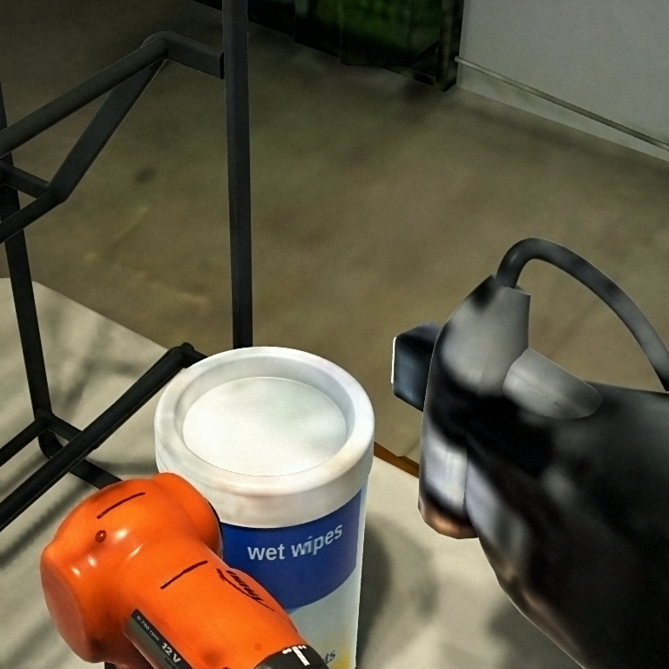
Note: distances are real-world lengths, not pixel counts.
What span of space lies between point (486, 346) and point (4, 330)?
1.943 feet

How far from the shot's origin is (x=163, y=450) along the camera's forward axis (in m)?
0.62

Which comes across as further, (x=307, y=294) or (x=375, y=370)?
(x=307, y=294)

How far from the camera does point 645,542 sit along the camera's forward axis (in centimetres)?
45.8

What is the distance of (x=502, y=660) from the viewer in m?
0.79

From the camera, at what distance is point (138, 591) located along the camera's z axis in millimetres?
511

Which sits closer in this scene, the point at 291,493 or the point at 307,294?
the point at 291,493

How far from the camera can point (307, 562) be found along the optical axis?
2.102ft

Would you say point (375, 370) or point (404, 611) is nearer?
point (404, 611)

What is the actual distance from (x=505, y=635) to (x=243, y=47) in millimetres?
410

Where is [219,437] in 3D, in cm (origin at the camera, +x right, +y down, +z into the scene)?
(-5.8, 5.2, 64.2)

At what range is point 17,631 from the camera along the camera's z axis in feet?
2.58

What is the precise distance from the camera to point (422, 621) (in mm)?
805

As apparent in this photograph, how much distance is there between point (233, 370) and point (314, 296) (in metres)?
1.75

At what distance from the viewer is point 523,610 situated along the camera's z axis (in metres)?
0.54

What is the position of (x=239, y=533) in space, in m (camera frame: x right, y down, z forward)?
(-0.046, 0.097, 0.621)
